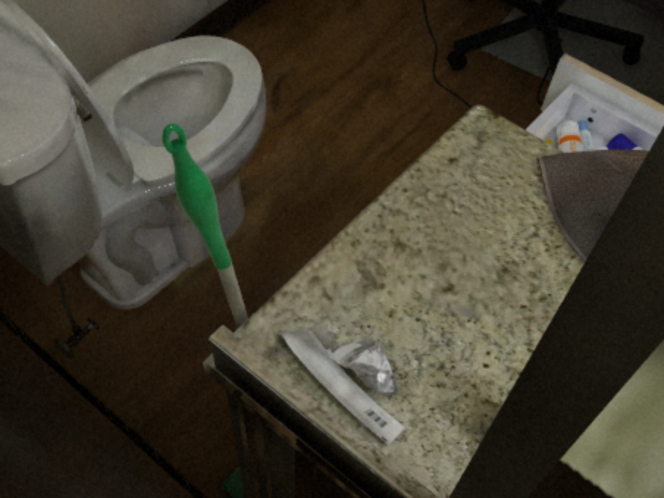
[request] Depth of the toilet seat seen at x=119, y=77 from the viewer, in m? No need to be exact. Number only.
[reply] 1.76
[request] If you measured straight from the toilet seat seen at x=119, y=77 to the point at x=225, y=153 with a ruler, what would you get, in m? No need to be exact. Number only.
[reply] 0.32
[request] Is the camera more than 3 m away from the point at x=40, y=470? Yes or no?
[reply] no
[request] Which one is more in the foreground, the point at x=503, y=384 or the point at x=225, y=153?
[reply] point at x=503, y=384
